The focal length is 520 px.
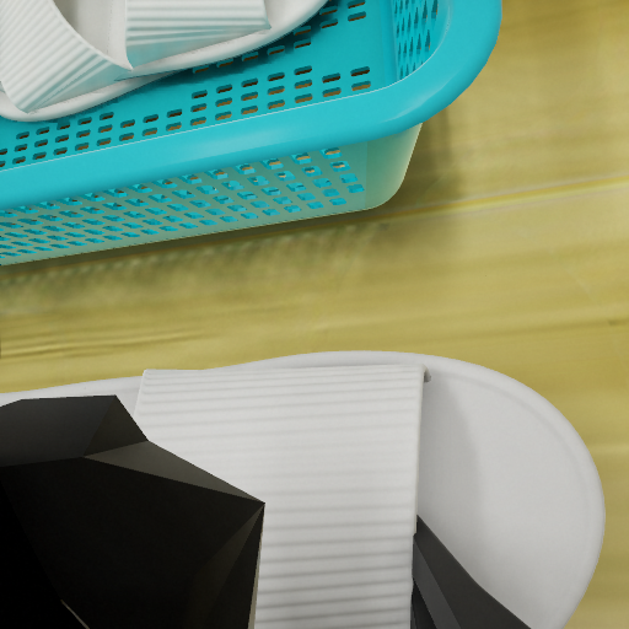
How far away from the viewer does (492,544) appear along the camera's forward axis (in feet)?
0.46

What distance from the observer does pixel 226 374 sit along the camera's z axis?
0.14 metres

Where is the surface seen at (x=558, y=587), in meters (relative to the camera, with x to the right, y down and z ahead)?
(0.063, 0.071, 0.135)

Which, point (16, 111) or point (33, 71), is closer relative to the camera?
point (33, 71)

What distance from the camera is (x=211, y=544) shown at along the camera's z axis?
18 mm

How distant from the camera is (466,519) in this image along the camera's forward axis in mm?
142

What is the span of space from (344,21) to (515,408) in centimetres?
22.4

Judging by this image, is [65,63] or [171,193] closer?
[171,193]

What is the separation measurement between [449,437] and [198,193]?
129 mm

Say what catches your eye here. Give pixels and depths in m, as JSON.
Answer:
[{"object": "blue plastic basket", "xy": [391, 39], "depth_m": 0.257}]

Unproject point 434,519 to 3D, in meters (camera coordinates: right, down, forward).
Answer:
(0.033, 0.057, 0.144)

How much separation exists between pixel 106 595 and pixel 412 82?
0.455ft

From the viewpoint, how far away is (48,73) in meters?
0.28

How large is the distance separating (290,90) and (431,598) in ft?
0.80

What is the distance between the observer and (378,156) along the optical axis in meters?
0.18

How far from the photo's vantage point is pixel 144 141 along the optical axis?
0.15 meters

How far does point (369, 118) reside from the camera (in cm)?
13.4

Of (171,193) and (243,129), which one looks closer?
(243,129)
